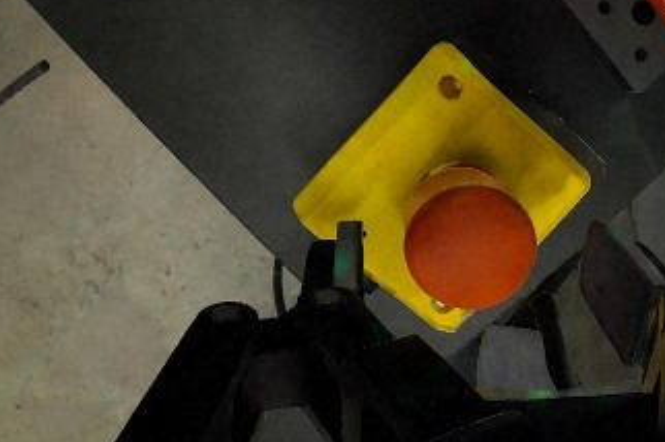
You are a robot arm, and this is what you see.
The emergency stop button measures 3.6cm across.
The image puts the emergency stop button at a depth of 16.9cm.
